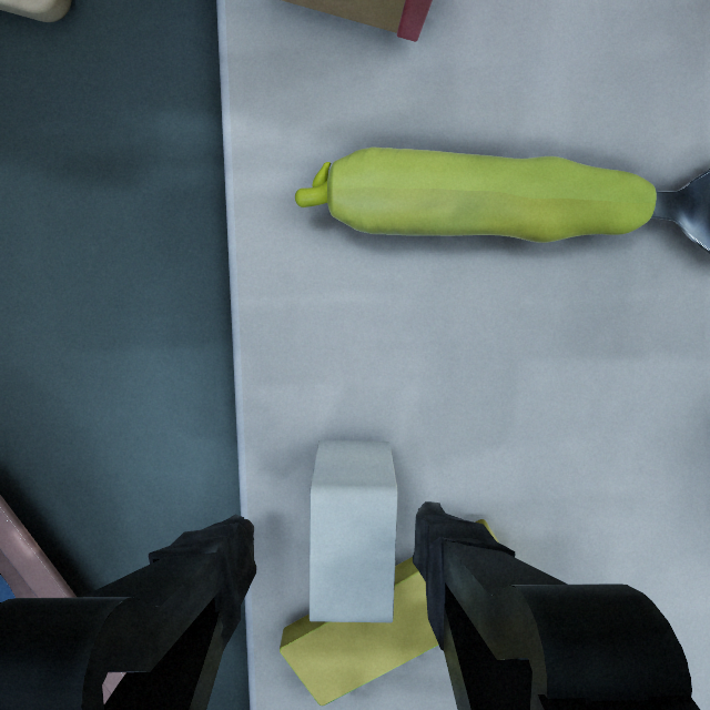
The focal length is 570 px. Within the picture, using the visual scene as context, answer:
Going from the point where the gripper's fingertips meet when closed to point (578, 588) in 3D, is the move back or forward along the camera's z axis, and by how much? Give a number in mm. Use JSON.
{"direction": "back", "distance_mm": 70}

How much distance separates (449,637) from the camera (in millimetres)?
120

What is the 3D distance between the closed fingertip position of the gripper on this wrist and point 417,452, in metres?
0.036

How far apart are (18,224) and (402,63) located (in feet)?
0.384

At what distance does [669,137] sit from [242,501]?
160 mm

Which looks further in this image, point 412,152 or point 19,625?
point 412,152

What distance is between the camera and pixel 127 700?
10.9 cm

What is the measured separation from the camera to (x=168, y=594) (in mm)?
100

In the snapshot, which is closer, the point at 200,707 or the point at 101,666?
the point at 101,666

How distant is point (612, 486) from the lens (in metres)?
0.174

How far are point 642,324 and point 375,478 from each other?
90 millimetres

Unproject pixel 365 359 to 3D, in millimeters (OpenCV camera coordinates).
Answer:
(3, 1, 167)

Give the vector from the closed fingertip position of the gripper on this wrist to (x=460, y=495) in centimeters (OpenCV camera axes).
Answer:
(3.7, -0.4, 2.2)

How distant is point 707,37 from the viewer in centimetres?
14.9

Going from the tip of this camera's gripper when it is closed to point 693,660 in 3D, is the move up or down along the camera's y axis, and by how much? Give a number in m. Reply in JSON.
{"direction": "down", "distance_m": 0.053}

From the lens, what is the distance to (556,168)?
0.141 metres

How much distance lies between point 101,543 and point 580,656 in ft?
0.521

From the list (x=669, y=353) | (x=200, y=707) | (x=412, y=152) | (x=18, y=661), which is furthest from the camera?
(x=669, y=353)

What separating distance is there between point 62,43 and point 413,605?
0.187 metres

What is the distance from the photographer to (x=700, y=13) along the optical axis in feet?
0.486

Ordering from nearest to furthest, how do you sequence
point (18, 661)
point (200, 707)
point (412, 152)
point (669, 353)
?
point (18, 661) → point (200, 707) → point (412, 152) → point (669, 353)

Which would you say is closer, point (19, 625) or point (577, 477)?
point (19, 625)

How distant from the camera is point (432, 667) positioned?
0.188 m

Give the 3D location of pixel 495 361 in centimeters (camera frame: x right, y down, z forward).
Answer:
(4.1, 0.2, 16.7)

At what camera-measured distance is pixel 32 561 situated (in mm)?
172

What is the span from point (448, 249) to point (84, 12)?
0.383 ft

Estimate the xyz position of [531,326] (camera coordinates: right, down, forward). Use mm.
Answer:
(51, -8, 165)
